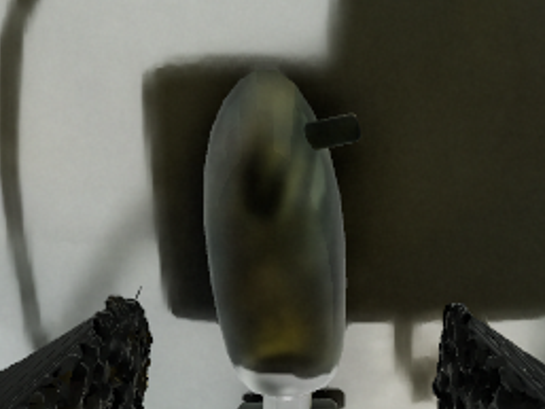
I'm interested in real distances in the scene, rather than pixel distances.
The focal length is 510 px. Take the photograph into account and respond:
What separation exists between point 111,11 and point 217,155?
0.129 feet

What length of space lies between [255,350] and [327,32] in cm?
7.3

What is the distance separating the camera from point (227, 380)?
0.153 meters

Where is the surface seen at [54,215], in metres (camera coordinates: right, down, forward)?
(-0.057, 0.003, 0.126)

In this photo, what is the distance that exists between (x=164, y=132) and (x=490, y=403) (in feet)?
0.284

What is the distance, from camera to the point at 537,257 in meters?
0.127

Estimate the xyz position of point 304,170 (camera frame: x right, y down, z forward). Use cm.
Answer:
(0.6, -0.7, 9.9)

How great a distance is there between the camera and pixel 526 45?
0.327 ft

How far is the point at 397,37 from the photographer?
0.101 metres

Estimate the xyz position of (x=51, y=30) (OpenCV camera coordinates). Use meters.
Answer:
(-0.050, -0.038, 0.103)

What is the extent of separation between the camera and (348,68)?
10.5 centimetres

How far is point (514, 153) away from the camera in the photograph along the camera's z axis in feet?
0.369

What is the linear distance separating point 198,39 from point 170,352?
0.092 m

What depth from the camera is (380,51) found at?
103mm

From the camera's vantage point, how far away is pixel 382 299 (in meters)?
0.135

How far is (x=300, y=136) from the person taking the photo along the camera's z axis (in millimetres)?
100

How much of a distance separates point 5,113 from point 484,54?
0.113 meters

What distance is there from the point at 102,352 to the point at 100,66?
0.062 metres
